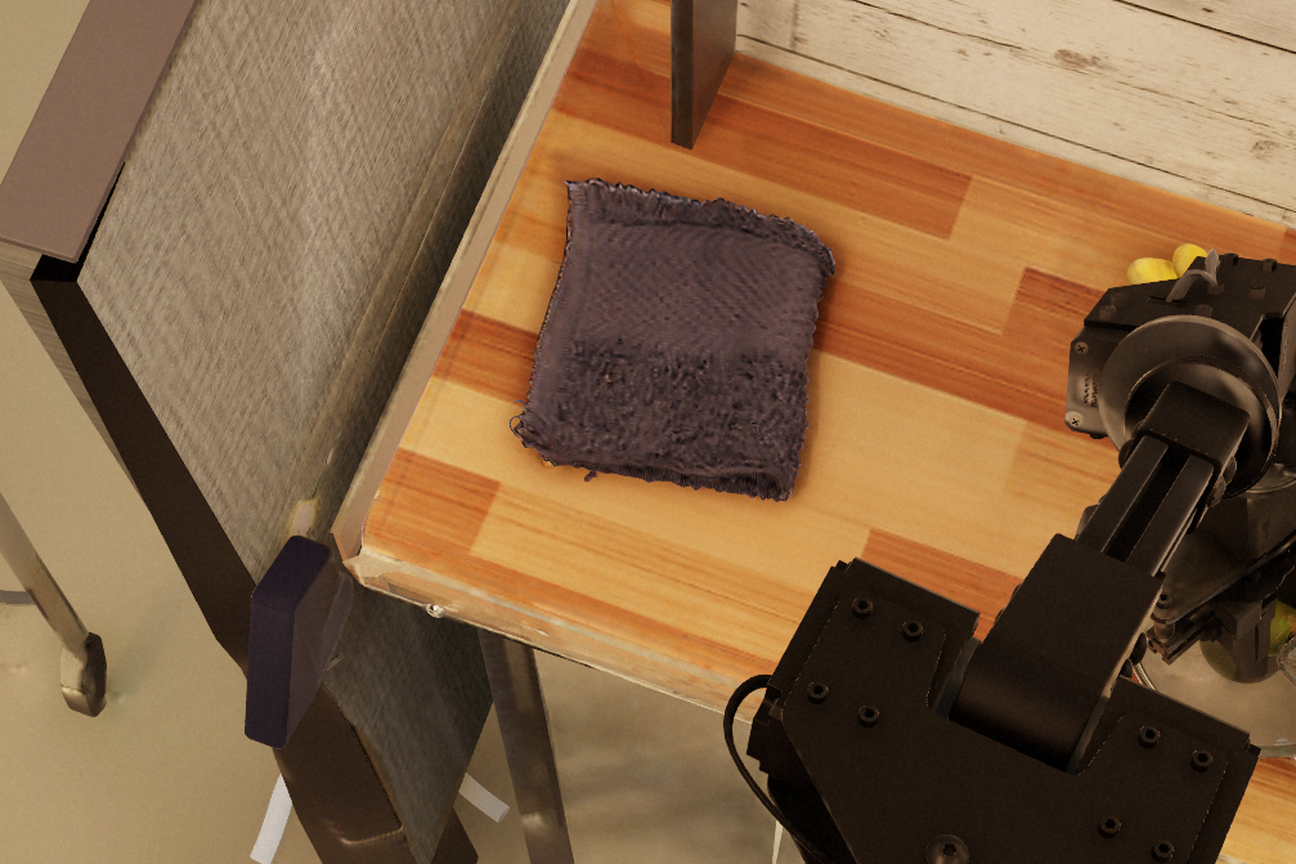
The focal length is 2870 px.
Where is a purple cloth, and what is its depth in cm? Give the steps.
Pixel: (689, 379)
Opposite edges: (649, 482), (697, 199)
Size in pixels = sqrt((697 - 649)**2 + (482 - 199)**2) = 287 px
Actual size ~ 11.2 cm
Depth = focal length * actual size / size in pixels = 2870 * 11.2 / 287 = 112.0 cm
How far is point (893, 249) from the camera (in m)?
1.08
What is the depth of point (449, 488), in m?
1.05
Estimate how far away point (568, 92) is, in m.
1.11
